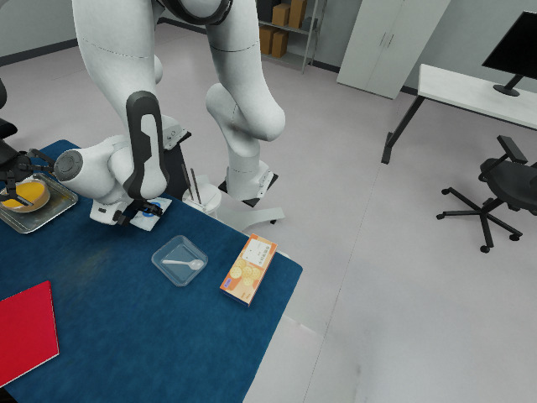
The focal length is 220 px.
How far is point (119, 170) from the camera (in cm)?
48.5
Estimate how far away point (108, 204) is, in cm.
56.0
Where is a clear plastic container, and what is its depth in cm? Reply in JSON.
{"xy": [185, 249], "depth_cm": 71.3}
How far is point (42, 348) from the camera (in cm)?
51.9
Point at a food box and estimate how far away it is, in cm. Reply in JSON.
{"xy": [255, 263], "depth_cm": 65.8}
